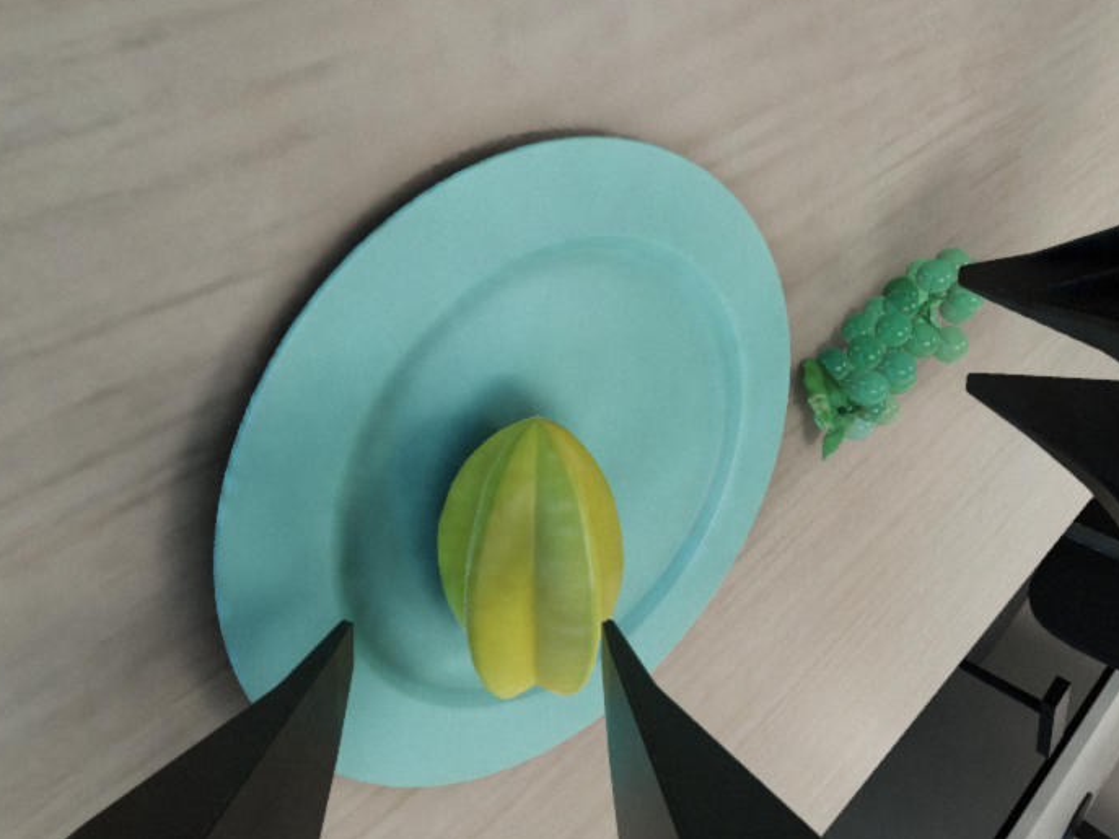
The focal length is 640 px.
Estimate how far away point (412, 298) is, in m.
0.179
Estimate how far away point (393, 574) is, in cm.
21.0
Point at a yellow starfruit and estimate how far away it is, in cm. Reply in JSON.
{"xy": [530, 530], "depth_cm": 18.3}
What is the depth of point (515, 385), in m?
0.216
